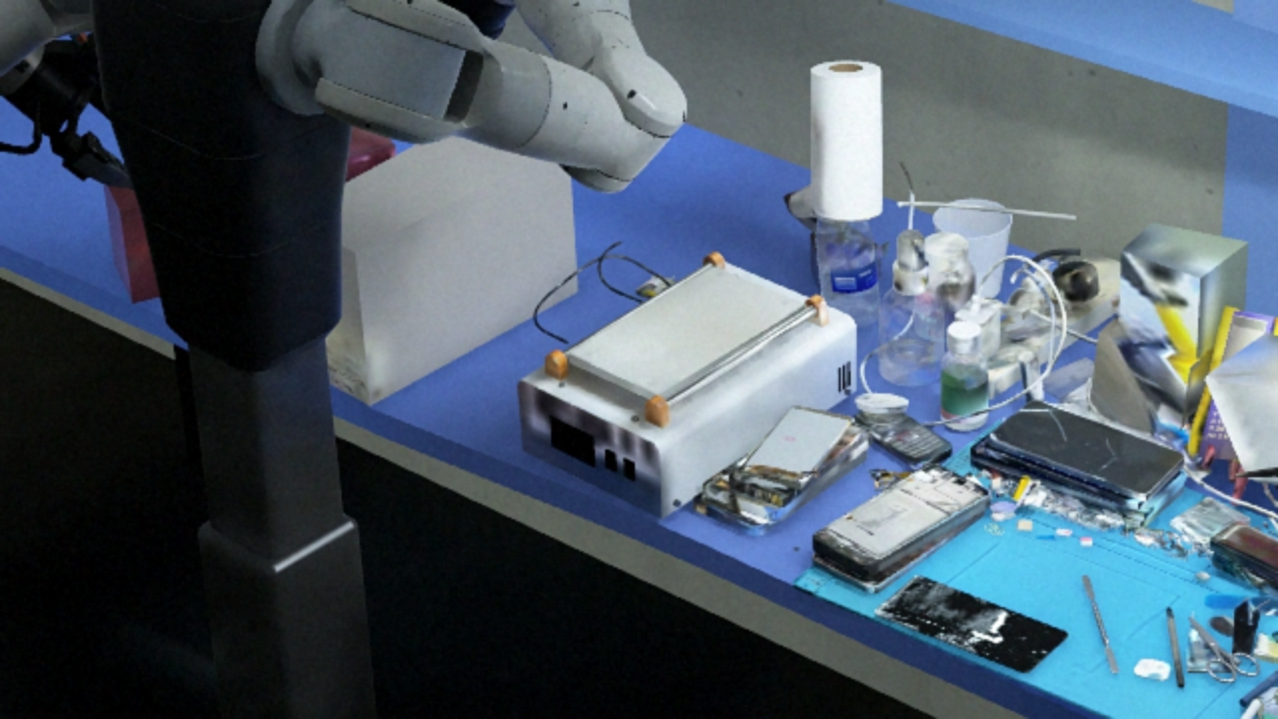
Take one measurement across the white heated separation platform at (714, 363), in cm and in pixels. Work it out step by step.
Physical span ≈ 30.6 cm
Opposite edges: (557, 468), (819, 295)
Apparent span = sqrt((819 - 557)^2 + (468 - 295)^2) = 314 px
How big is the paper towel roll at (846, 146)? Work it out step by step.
Physical span ≈ 15.9 cm
Opposite edges: (846, 62), (846, 221)
Apparent span = 221 - 62 = 159 px
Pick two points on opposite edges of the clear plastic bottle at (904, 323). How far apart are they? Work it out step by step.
Physical span ≈ 6.5 cm
Opposite edges: (878, 323), (944, 323)
Apparent span = 944 - 878 = 66 px
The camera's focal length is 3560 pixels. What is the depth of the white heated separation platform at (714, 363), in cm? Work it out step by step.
Depth = focal length * physical span / apparent span = 3560 * 30.6 / 314 = 346.9 cm
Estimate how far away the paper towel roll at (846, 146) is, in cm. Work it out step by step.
Depth = focal length * physical span / apparent span = 3560 * 15.9 / 159 = 356.0 cm
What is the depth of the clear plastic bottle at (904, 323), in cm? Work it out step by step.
Depth = focal length * physical span / apparent span = 3560 * 6.5 / 66 = 350.6 cm
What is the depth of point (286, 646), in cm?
347.6
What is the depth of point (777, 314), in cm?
345.2
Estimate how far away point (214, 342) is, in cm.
330.1
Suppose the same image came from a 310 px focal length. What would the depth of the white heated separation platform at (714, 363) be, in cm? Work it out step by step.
Depth = focal length * physical span / apparent span = 310 * 30.6 / 314 = 30.2 cm
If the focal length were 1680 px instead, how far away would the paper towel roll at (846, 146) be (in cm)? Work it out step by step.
Depth = focal length * physical span / apparent span = 1680 * 15.9 / 159 = 168.0 cm
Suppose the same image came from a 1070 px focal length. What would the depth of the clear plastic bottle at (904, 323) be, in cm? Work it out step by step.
Depth = focal length * physical span / apparent span = 1070 * 6.5 / 66 = 105.4 cm
